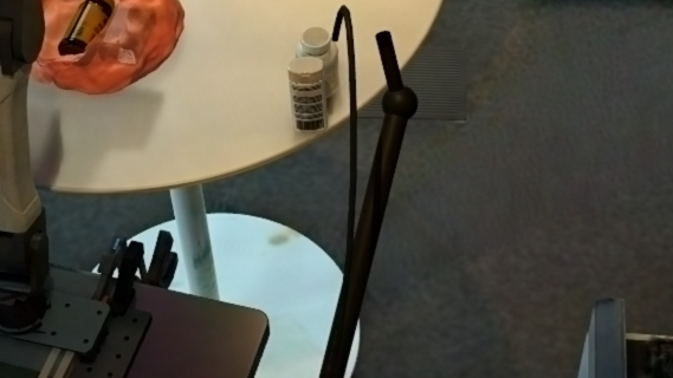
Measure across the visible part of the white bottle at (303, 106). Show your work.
Physical size ~ 4.6 cm
Edges: (291, 107), (326, 105)
Size in pixels = sqrt((326 - 291)**2 + (107 - 105)**2) = 35 px
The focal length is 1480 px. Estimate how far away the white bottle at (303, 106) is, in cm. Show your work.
Distance = focal length * physical size / size in pixels = 1480 * 4.6 / 35 = 194.5 cm
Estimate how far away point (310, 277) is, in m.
3.049
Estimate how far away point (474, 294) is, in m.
3.038
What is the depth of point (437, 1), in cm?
210.1
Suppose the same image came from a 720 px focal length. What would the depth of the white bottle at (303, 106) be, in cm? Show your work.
Distance = focal length * physical size / size in pixels = 720 * 4.6 / 35 = 94.6 cm
